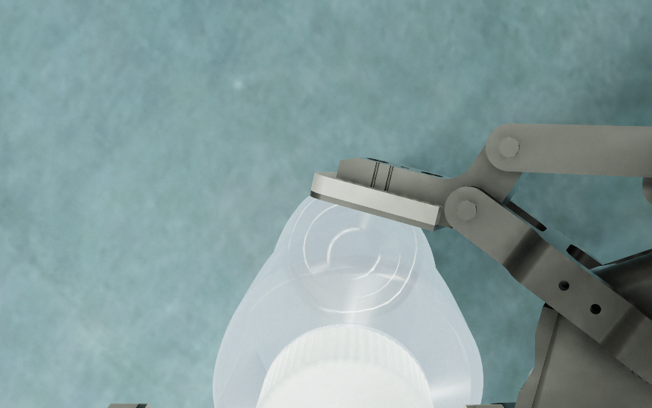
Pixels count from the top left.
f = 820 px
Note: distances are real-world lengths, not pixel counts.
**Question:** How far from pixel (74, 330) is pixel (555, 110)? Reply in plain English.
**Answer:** I get 19.8 cm.

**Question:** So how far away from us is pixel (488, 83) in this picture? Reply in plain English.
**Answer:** It's roughly 29.9 cm from the lens.

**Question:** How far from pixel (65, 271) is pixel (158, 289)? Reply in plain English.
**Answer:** That's roughly 3.6 cm.

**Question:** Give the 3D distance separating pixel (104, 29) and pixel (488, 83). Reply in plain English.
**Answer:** Looks like 14.1 cm.

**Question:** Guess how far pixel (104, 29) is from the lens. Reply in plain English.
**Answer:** About 29.8 cm from the camera.

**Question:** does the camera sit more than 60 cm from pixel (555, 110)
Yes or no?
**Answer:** No

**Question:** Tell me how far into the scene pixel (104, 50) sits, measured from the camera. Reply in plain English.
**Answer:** Pixel (104, 50) sits about 29.9 cm away.

